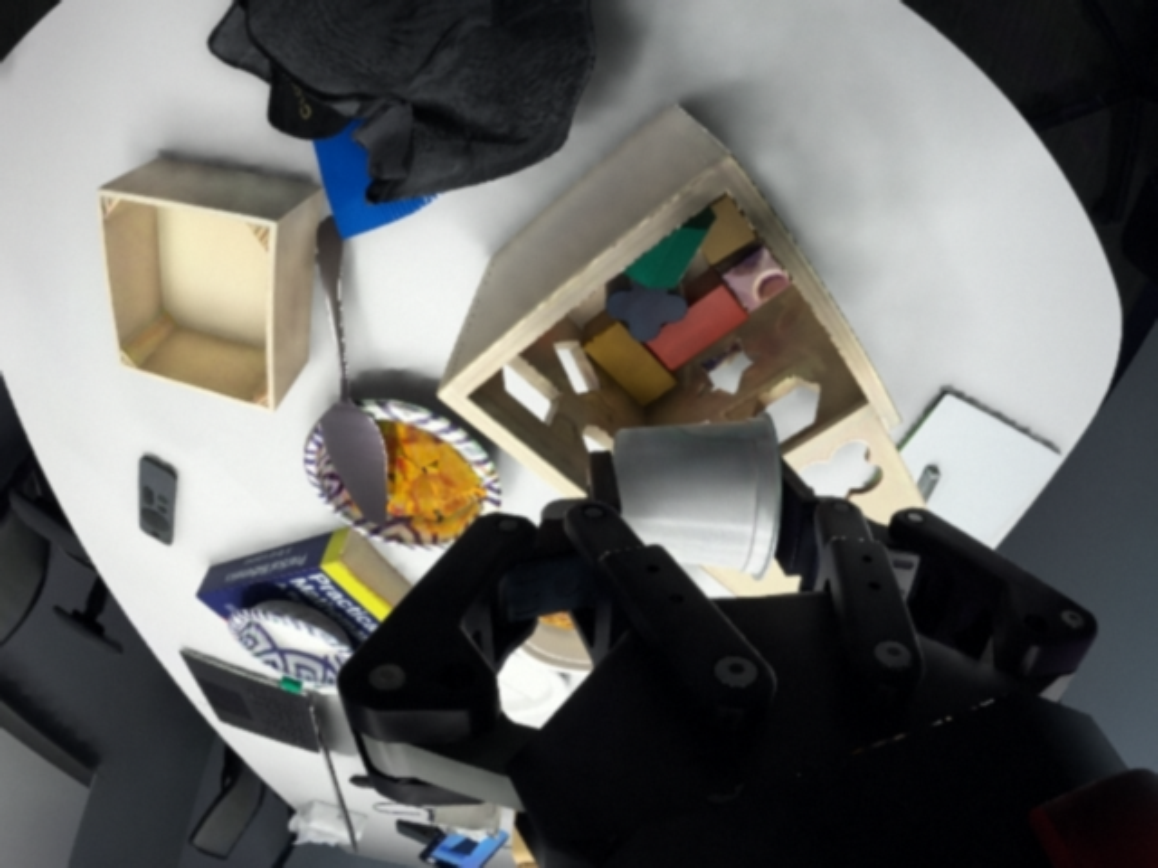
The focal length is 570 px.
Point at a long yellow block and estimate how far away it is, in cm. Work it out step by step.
Pixel: (612, 342)
Opposite edges: (589, 320), (663, 393)
Apparent size = √((663 - 589)² + (393 - 320)²) = 104 px
Actual size ≈ 6.3 cm
Depth = focal length · actual size / apparent size = 570 · 6.3 / 104 = 34.5 cm
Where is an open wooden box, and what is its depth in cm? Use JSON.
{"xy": [252, 243], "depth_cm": 30.8}
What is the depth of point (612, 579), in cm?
9.6
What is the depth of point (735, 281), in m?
0.294
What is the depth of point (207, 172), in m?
0.268
